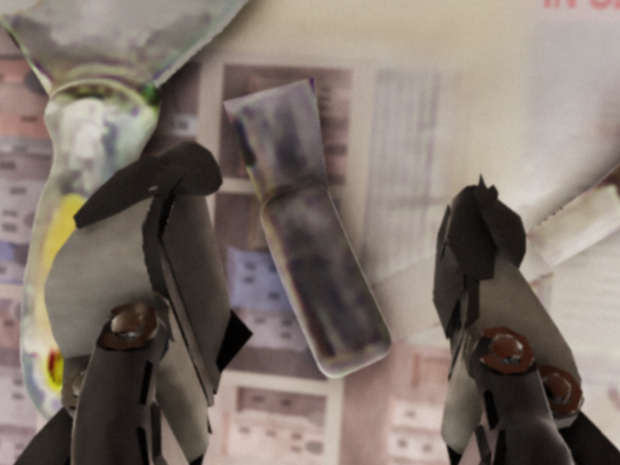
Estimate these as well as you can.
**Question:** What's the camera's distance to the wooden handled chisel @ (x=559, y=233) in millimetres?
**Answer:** 161 mm

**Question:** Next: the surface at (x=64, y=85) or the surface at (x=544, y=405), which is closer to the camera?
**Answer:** The surface at (x=544, y=405)

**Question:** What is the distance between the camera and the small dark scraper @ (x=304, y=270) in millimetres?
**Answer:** 165 mm

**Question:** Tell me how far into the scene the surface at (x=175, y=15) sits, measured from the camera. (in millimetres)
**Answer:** 174 mm

